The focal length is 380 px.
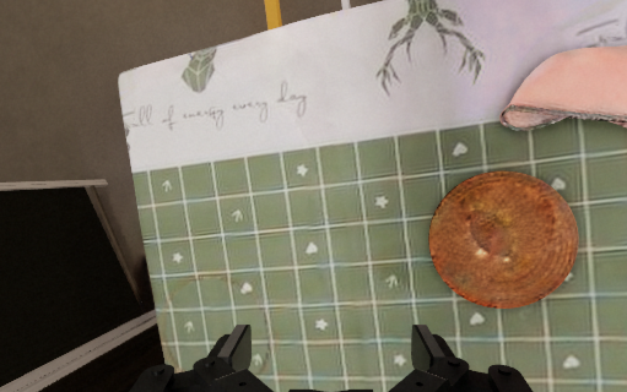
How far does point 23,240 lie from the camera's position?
1.11 m

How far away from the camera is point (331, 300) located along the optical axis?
1.566ft

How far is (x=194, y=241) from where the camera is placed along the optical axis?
1.733 feet

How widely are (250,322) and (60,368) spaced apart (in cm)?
84.3

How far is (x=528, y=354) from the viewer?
41.4cm

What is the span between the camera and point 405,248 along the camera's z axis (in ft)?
1.46

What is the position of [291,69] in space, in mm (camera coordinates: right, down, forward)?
(-26, -155, 472)

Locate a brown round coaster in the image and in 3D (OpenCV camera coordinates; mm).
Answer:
[493, 230], at (201, 39, 412)

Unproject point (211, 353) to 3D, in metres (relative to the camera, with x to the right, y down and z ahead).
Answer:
(-0.046, 0.072, 0.174)

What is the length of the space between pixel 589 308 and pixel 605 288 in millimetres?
27

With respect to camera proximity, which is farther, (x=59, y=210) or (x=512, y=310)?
(x=59, y=210)

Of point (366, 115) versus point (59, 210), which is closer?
point (366, 115)

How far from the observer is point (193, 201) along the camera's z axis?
20.64 inches

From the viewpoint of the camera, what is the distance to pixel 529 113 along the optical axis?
0.39 meters

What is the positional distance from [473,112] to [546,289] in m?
0.21

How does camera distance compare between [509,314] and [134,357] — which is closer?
[509,314]

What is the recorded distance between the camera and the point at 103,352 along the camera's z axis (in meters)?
1.16

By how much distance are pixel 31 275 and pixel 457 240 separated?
1165mm
